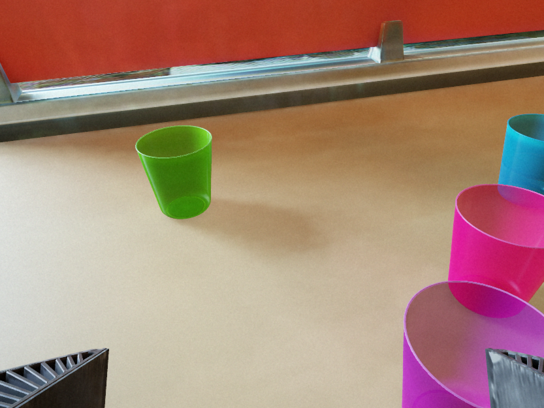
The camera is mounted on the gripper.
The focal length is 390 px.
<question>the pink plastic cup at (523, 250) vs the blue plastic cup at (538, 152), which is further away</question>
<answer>The blue plastic cup</answer>
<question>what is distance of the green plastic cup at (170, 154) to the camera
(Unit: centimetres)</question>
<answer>44.2 cm</answer>
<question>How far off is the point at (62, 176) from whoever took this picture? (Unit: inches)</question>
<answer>20.3 in</answer>
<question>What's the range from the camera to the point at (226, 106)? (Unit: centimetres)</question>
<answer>70.1 cm</answer>
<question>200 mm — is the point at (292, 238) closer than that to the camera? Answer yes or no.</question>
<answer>No</answer>
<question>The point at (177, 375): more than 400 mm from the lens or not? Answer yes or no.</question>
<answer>No</answer>
